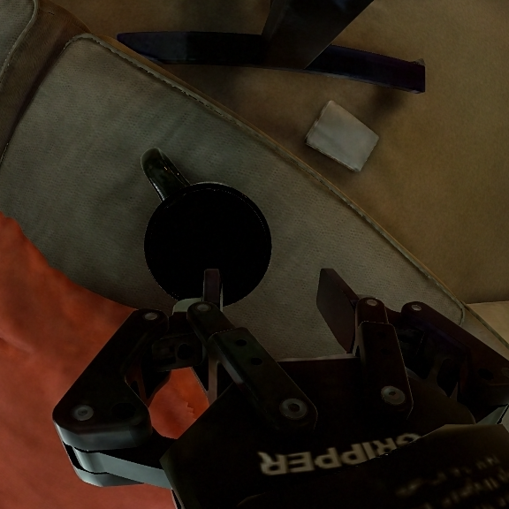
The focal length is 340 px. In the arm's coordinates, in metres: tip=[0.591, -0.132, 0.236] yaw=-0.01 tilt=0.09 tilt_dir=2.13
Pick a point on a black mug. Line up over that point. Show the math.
Black mug: pixel (185, 227)
Where the gripper would land: (247, 226)
Offset right in the image ~ -0.057 m
Offset up in the image ~ -0.002 m
Image right, in the arm's axes = (cos(yaw), sin(yaw)) = (cos(-0.01), sin(-0.01)) = (1.000, -0.010)
Image up, in the arm's axes = (-sin(yaw), cos(yaw)) = (0.010, 1.000)
Move = offset right * image right + offset up * image up = -0.057 * (1.000, -0.010) + (-0.002) * (0.010, 1.000) = (-0.057, -0.001) m
Target = tip + move = (0.591, -0.132) + (-0.057, -0.001) = (0.534, -0.133) m
Distance to move = sqrt((-0.057)**2 + (-0.001)**2) = 0.057 m
Already lined up (within 0.02 m)? 0.057 >= 0.02, so no
